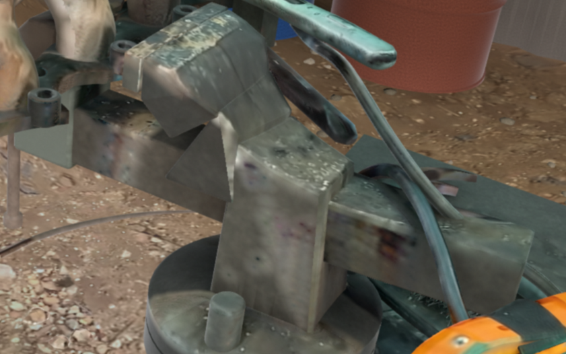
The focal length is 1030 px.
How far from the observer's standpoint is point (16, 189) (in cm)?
84.9

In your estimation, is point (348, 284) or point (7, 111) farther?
point (348, 284)

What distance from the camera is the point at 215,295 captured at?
27.87 inches

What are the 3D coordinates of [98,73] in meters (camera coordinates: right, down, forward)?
(-0.122, -0.068, 0.681)

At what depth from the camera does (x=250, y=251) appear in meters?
0.724

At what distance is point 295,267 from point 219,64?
148mm

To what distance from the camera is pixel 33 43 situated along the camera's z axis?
2.396 feet

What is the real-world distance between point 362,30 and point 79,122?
0.714 ft

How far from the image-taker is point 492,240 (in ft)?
2.188

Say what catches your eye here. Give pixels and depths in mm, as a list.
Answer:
- dark cables [413,195]: 679 mm

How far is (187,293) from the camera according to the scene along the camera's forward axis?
2.488 ft

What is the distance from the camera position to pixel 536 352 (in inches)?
19.63

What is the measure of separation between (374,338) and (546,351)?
0.863 feet

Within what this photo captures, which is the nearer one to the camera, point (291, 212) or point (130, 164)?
point (291, 212)

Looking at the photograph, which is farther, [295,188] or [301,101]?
[301,101]

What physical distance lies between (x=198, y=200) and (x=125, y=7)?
160 millimetres

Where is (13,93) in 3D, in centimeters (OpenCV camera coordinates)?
(-16.1, -5.0, 61.6)

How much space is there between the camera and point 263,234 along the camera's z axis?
71.2 cm
